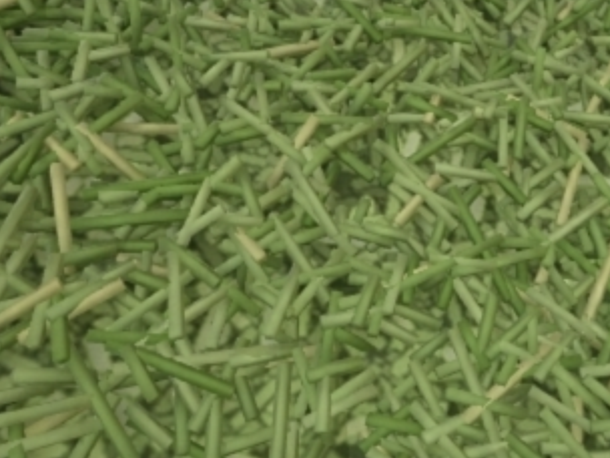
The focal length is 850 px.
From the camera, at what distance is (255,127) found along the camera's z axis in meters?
0.116

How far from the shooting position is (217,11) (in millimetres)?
130

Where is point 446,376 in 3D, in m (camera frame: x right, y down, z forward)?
(0.017, 0.018, 0.103)

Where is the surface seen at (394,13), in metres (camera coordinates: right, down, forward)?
(0.014, -0.034, 0.131)

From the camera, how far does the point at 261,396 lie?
10.2 centimetres

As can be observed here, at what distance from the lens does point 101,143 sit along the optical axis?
0.112 metres

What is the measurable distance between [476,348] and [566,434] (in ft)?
0.048

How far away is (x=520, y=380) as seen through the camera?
0.102 m

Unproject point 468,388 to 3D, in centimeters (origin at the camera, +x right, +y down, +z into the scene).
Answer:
(2.0, 1.9, 10.2)

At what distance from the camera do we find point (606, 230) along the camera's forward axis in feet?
0.375

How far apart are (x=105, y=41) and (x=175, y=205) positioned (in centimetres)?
2.7

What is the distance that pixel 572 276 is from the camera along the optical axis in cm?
11.1

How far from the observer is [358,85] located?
122 millimetres

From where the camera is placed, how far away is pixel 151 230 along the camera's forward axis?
0.110 meters
